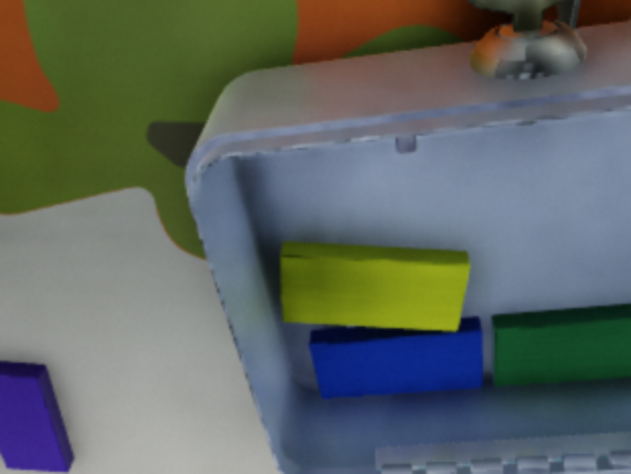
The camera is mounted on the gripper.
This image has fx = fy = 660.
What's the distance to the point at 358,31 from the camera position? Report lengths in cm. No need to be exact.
14
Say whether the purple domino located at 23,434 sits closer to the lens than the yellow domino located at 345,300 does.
No
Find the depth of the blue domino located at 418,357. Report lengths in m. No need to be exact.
0.17
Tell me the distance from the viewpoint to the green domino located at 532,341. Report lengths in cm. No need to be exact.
16
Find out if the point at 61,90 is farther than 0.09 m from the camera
Yes
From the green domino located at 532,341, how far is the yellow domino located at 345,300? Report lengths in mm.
49
